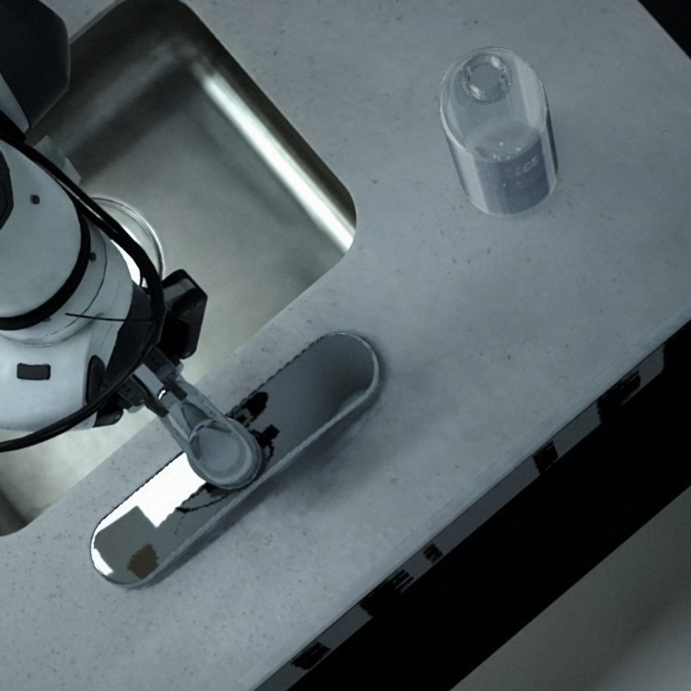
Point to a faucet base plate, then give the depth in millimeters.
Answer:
(148, 545), 2072 millimeters

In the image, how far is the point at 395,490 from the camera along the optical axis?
2072 mm

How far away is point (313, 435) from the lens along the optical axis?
2069 millimetres

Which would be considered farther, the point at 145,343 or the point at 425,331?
the point at 425,331

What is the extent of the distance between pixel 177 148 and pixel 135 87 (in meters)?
0.06

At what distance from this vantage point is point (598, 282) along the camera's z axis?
208.0 centimetres

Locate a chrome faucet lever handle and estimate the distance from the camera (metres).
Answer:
[219,455], 1.983 metres

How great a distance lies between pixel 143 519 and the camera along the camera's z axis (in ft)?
6.80

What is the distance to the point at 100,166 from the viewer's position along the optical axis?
229.6 centimetres

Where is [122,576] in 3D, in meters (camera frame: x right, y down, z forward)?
(-0.161, 0.167, 2.074)

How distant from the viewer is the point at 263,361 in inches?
82.64

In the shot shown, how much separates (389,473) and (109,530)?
207mm

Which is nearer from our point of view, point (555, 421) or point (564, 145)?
point (555, 421)

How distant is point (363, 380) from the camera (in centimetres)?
207.8

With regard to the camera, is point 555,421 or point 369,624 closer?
point 555,421

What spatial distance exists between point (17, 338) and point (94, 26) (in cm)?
59.0

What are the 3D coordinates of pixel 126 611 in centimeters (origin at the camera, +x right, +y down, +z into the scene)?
(-15.9, 19.3, 207.9)

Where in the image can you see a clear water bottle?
(498,112)

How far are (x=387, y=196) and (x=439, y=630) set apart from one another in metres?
0.90

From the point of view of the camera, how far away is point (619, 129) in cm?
209.8
